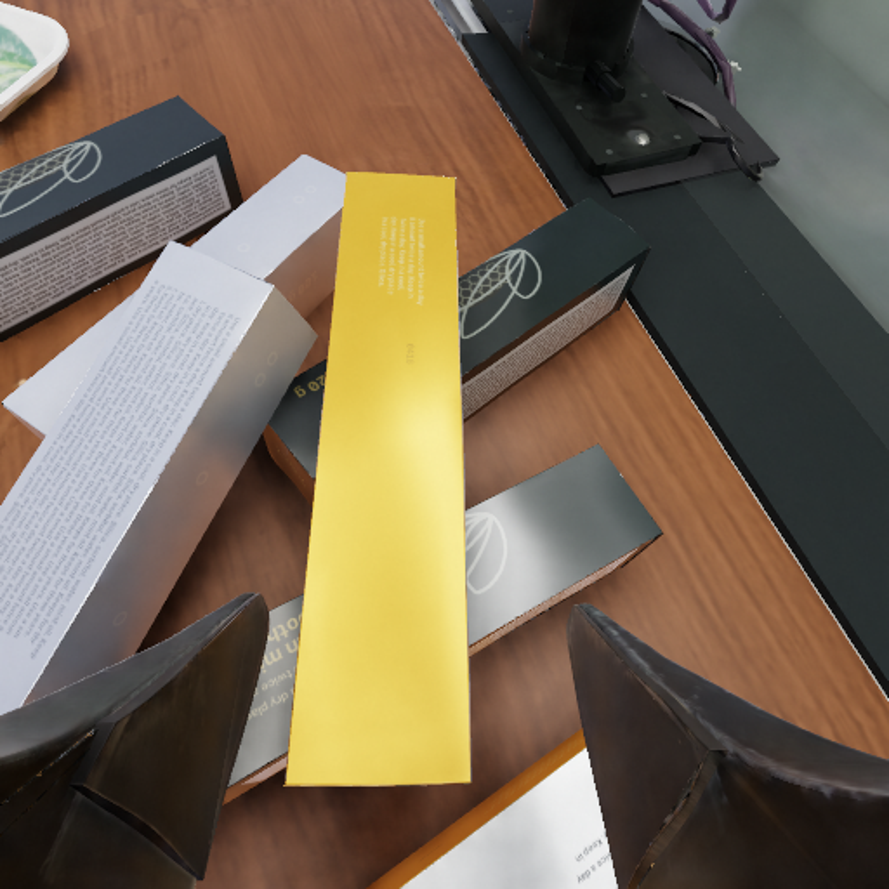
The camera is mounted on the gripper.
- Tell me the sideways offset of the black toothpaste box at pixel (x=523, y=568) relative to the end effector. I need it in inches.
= 1.3 to the right
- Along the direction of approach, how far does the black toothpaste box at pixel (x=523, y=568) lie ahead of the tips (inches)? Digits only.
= 1.4
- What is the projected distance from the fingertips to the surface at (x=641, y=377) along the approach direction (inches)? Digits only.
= 6.0
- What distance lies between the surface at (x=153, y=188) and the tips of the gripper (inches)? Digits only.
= 9.2
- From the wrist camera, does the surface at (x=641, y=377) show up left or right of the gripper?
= right
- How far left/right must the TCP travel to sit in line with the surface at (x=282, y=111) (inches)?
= 3.4 to the left
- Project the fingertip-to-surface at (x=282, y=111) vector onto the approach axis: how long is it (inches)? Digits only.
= 12.5
